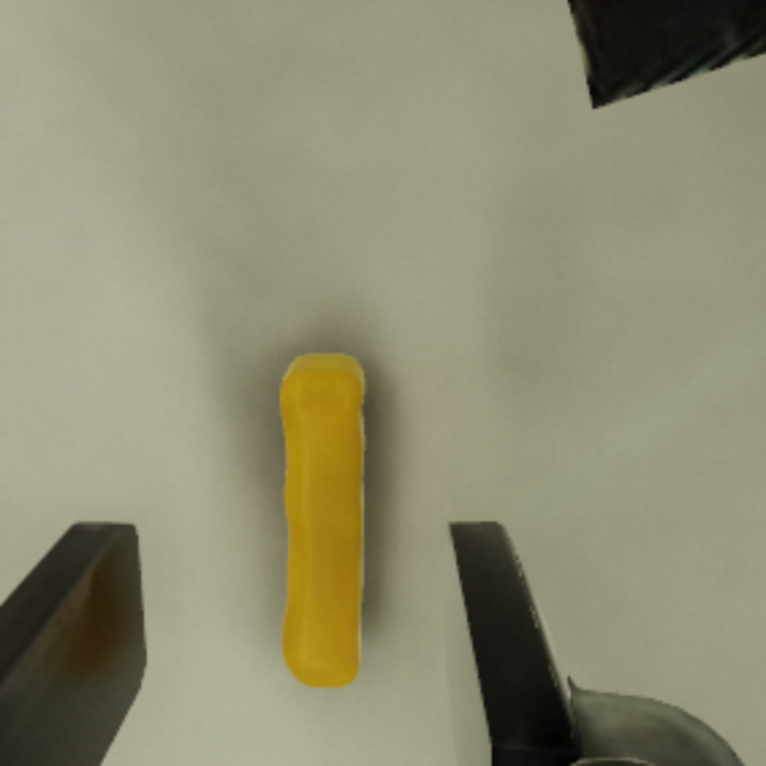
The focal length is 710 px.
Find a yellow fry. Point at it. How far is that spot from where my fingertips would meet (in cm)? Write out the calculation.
Where the fingertips would meet: pixel (290, 590), depth ≈ 8.9 cm
Yellow fry: pixel (324, 636), depth ≈ 11.0 cm
Ahead = object depth - fingertip depth = 11.0 - 8.9 = 2.1 cm
Right of the fingertips ≈ 0.3 cm
Down from the fingertips ≈ 1.4 cm
Straight-line distance = sqrt(ahead^2 + right^2 + down^2) = sqrt(2.1^2 + 0.3^2 + 1.4^2) = 2.5 cm
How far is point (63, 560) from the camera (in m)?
0.074
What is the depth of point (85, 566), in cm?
7.3
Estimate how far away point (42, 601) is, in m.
0.067
